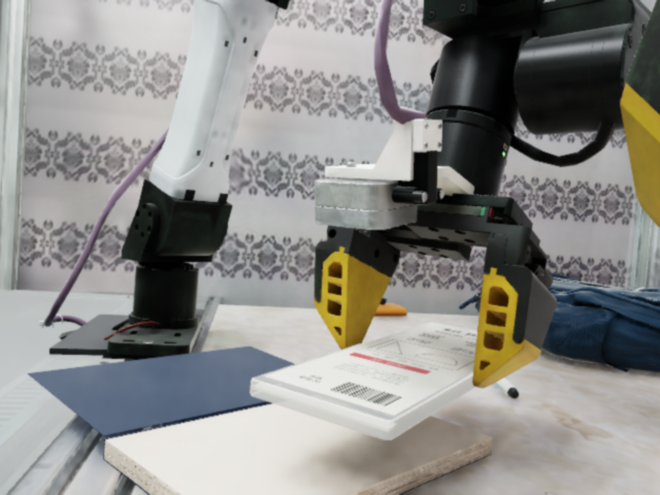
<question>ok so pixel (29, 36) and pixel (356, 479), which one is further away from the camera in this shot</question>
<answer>Pixel (29, 36)</answer>
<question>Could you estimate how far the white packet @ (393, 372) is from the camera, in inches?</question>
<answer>Approximately 12.2 inches</answer>
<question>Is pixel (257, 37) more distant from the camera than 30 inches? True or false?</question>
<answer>False</answer>
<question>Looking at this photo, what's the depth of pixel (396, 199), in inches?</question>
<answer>Approximately 11.0 inches</answer>
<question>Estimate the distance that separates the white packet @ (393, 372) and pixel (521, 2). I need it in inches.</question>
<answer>Approximately 8.5 inches</answer>
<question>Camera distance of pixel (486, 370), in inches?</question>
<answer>Approximately 12.1 inches</answer>
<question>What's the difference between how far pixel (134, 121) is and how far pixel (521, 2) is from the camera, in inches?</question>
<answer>Approximately 23.2 inches</answer>
